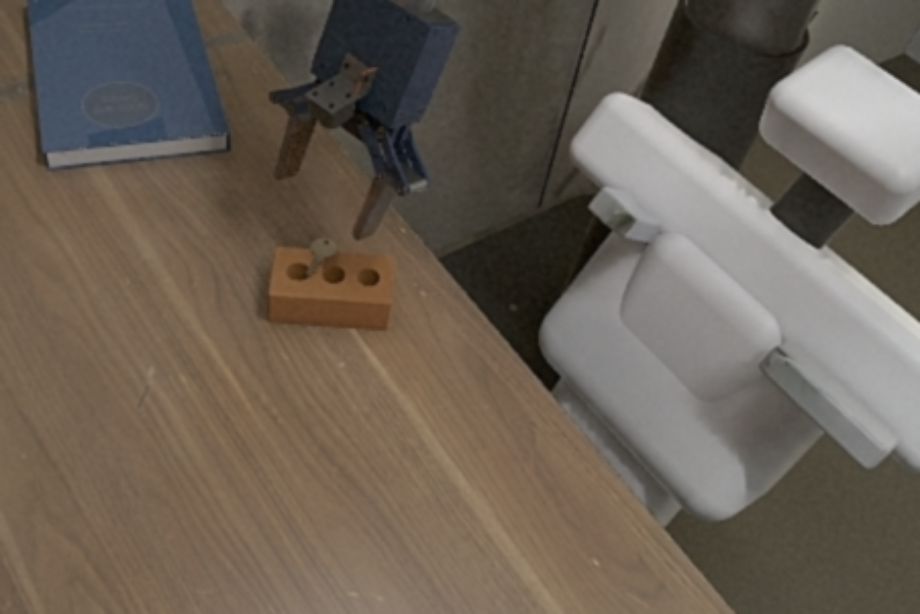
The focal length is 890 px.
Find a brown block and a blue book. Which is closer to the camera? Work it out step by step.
Brown block: pixel (347, 284), depth ~ 73.7 cm
Blue book: pixel (123, 54), depth ~ 89.5 cm
Comparison: 73.7 < 89.5
Closer: brown block
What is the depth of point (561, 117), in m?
1.98
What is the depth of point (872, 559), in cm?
170.3
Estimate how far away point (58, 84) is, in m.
0.84
